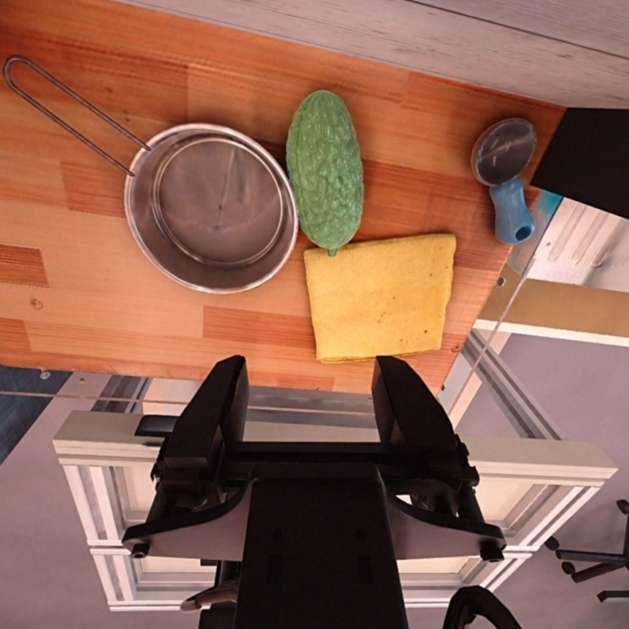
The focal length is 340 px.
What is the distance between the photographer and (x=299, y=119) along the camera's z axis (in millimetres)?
172

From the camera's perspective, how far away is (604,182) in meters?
0.177

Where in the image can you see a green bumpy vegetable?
(319,157)

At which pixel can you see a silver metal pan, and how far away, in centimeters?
(193, 223), 22.3 centimeters

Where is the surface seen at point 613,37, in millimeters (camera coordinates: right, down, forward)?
(69, -64, 80)

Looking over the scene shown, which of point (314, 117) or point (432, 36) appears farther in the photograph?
point (314, 117)

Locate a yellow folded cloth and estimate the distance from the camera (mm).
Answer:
(353,310), 265 mm

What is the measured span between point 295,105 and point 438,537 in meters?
0.209

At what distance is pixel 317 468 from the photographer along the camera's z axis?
0.240ft

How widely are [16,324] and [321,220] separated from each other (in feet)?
0.799

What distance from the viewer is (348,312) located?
0.265 metres

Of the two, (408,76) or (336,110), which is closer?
(336,110)

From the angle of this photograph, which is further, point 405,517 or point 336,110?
point 336,110

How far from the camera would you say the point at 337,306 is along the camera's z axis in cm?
26.1

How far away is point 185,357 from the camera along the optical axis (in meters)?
0.282

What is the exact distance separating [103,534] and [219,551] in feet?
1.614

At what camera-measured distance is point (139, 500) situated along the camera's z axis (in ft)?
1.540

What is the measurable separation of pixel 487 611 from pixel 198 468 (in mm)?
74

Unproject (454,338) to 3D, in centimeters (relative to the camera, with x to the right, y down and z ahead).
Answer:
(11.9, 2.0, 29.4)

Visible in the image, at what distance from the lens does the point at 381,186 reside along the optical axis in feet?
0.726
